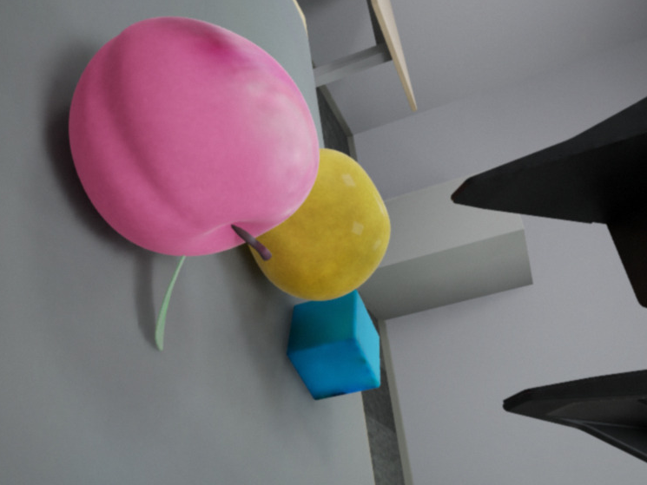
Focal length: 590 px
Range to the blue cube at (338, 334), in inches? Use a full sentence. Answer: In camera coordinates, the blue cube at (338, 334) has a depth of 12 inches.
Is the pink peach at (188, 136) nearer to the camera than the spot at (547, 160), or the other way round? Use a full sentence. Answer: Of the two, the spot at (547, 160) and the pink peach at (188, 136), the one nearest the camera is the pink peach at (188, 136).
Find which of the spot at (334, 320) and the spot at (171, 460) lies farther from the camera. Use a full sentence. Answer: Between the spot at (334, 320) and the spot at (171, 460), the more distant from the lens is the spot at (334, 320).
